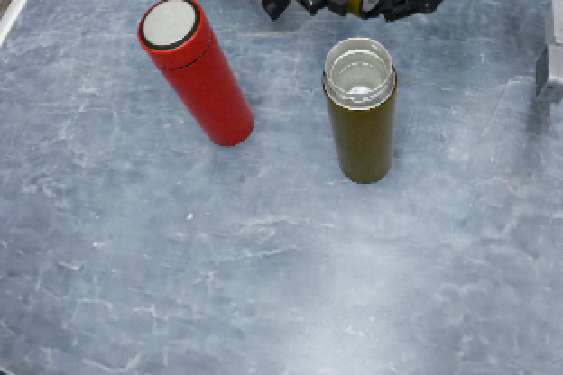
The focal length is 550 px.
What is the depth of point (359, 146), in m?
0.531
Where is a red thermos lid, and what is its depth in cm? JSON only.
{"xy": [175, 31], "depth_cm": 46.4}
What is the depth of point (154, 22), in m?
0.470
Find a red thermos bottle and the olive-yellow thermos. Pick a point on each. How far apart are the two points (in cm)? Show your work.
Red thermos bottle: at (219, 100), depth: about 56.6 cm
Olive-yellow thermos: at (369, 150), depth: about 54.0 cm
Gap across the image: about 16.4 cm
Depth gap = 56.6 - 54.0 = 2.6 cm
Distance = sqrt(gap across the image^2 + depth gap^2) = sqrt(16.4^2 + 2.6^2) = 16.6 cm
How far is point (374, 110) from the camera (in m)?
0.458
